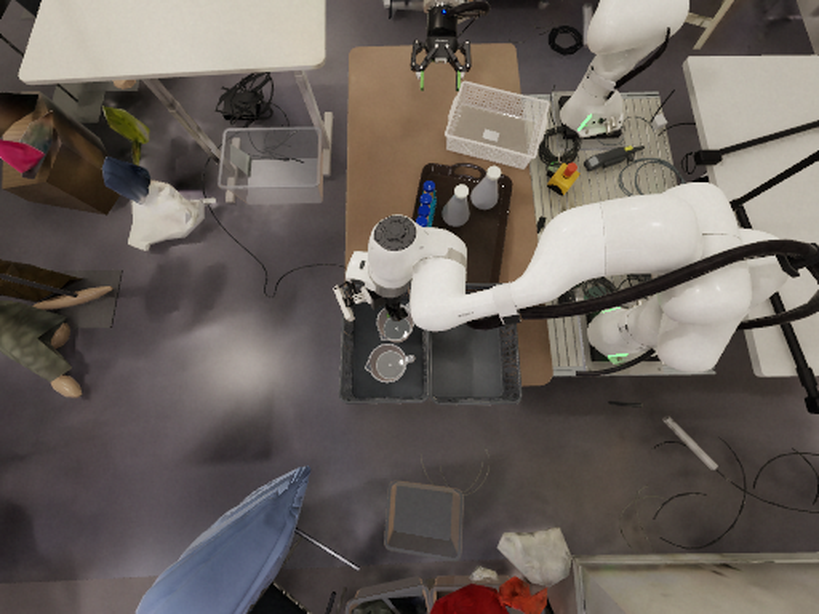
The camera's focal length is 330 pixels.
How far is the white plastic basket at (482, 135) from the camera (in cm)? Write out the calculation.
Real size ≈ 30.0 cm
Edge pixels: (449, 113), (543, 137)
Size in pixels = √((543 − 449)² + (137 − 113)²) = 97 px
Depth = focal length × real size / size in pixels = 330 × 30.0 / 97 = 102.1 cm
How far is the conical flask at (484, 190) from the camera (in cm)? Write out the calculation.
Real size ≈ 9.8 cm
Edge pixels: (483, 209), (485, 177)
Size in pixels = √((485 − 483)² + (209 − 177)²) = 32 px
Depth = focal length × real size / size in pixels = 330 × 9.8 / 32 = 101.1 cm
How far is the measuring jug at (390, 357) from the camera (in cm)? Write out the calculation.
Real size ≈ 10.4 cm
Edge pixels: (376, 377), (399, 347)
Size in pixels = √((399 − 376)² + (377 − 347)²) = 38 px
Depth = focal length × real size / size in pixels = 330 × 10.4 / 38 = 90.3 cm
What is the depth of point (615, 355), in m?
1.021
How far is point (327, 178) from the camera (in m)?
2.089
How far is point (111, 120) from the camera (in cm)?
175.1
